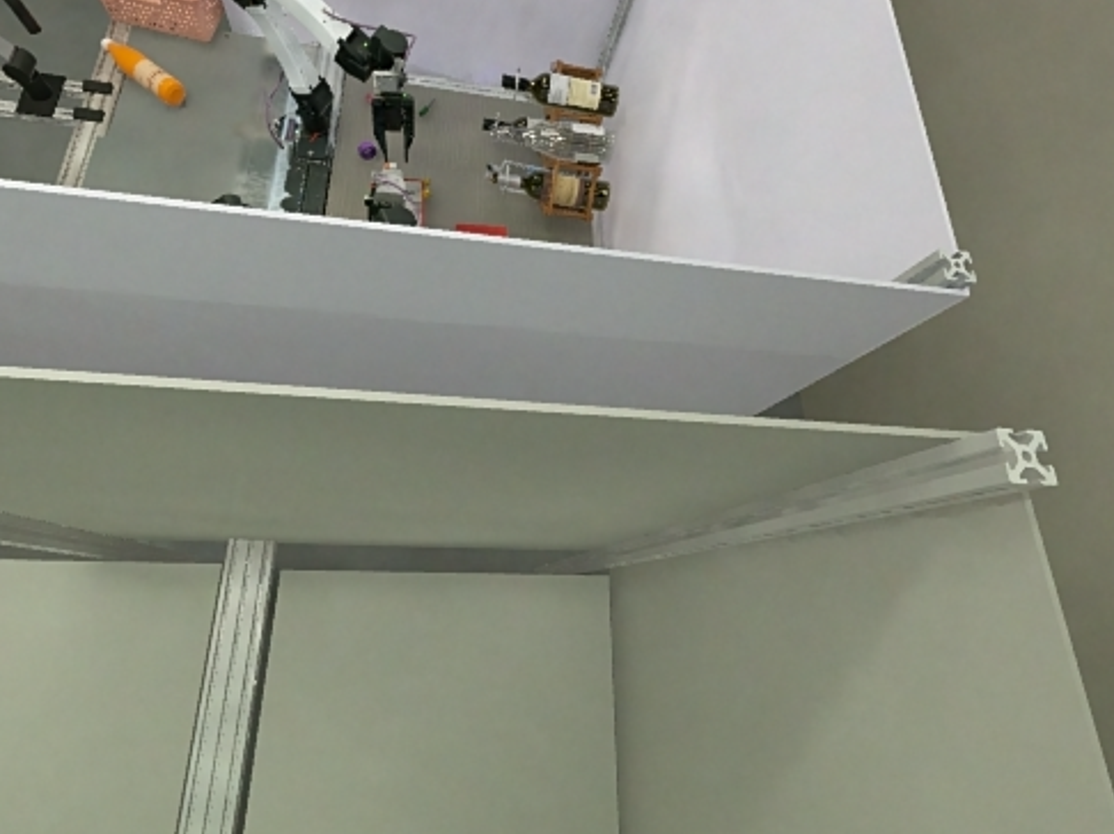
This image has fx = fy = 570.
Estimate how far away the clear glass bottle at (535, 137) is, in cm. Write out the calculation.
Real size ≈ 29.3 cm
Endpoints: (491, 132), (613, 147)
Apparent size = √((613 - 491)² + (147 - 132)²) = 123 px
Depth = focal length · real size / apparent size = 570 · 29.3 / 123 = 135.8 cm
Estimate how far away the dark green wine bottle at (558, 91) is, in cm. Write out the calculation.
Real size ≈ 25.3 cm
Endpoints: (518, 83), (618, 103)
Apparent size = √((618 - 518)² + (103 - 83)²) = 102 px
Depth = focal length · real size / apparent size = 570 · 25.3 / 102 = 141.4 cm
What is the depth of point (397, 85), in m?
1.138
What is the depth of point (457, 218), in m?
1.510
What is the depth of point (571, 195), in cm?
139.2
